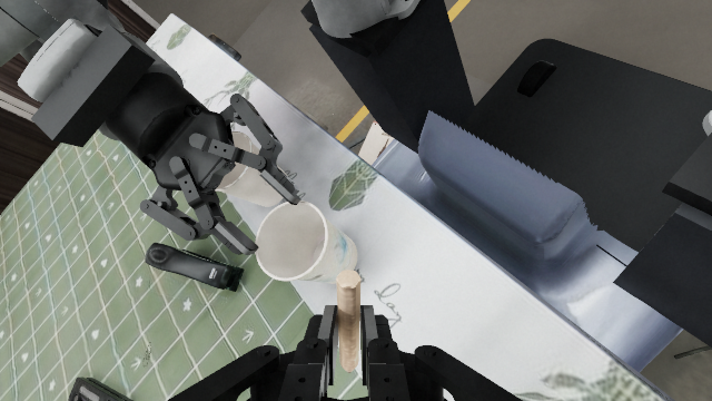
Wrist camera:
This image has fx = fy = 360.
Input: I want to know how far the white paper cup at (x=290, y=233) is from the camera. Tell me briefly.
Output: Roughly 36.1 cm.
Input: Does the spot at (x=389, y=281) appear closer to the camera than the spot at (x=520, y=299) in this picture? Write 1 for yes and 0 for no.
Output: 0
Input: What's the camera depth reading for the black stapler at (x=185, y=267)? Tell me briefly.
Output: Depth: 40.9 cm.
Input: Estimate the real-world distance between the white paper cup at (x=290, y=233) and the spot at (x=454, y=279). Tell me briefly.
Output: Approximately 16.3 cm.
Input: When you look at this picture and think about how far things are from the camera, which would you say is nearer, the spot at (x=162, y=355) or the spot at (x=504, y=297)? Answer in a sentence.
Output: The spot at (x=504, y=297) is nearer.
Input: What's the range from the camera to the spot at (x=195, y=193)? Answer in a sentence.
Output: It's roughly 30.9 cm from the lens.
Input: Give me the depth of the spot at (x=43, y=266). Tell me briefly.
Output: Around 64.3 cm.
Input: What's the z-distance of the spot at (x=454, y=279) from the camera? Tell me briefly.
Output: 32.0 cm from the camera.
